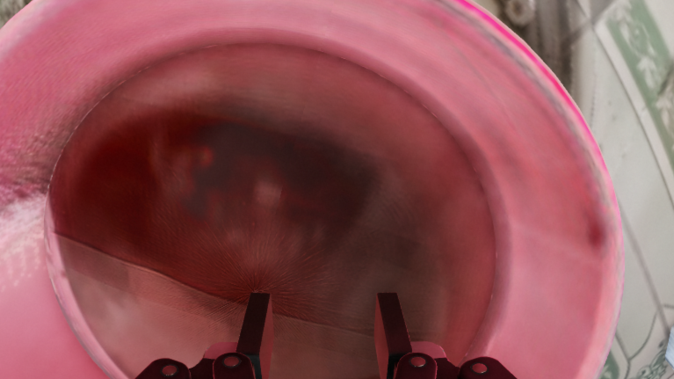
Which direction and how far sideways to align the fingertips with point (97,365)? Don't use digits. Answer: Thirteen centimetres left
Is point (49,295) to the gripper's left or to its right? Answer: Left
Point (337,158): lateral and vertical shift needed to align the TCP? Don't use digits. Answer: One centimetre right; six centimetres up
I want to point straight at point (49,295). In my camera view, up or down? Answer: Down
